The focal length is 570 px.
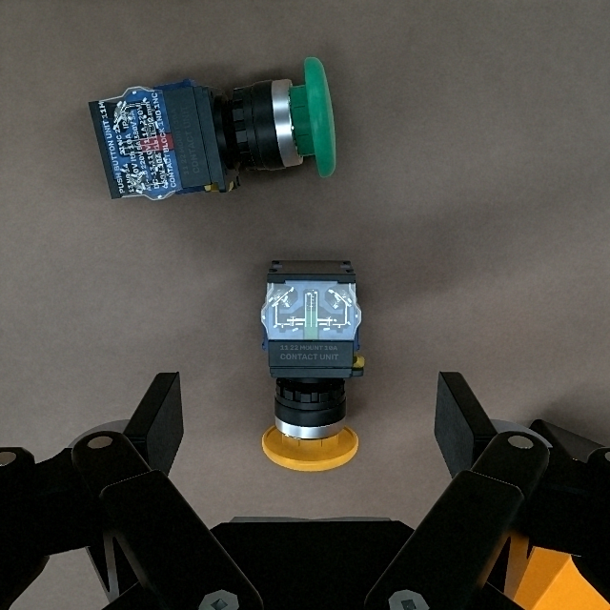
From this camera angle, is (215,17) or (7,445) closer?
(215,17)

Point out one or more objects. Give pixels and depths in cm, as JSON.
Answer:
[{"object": "green push button", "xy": [154, 155], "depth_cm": 19.2}, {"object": "yellow push button", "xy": [323, 307], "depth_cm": 20.9}]

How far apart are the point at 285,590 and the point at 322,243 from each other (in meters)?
0.16

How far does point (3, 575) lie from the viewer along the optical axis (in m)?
0.12

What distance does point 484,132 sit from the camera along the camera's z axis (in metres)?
0.22

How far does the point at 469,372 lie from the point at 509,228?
65 millimetres

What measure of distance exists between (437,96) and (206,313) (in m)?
0.13

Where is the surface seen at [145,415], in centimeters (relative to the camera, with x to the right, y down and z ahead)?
(-3.9, 2.7, 13.9)

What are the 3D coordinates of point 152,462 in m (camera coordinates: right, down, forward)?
(-0.036, 0.038, 0.136)

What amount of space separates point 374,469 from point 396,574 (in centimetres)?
18.9

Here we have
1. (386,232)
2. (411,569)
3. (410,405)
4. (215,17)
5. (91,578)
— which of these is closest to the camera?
(411,569)

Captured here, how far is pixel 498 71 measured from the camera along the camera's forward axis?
8.36 inches

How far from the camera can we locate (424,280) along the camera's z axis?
23.8cm

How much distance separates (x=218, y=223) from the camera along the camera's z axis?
9.07 inches

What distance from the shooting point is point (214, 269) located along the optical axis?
23.6 cm

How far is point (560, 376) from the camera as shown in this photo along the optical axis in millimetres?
251

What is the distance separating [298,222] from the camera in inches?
9.06

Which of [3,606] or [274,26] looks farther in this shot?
[274,26]
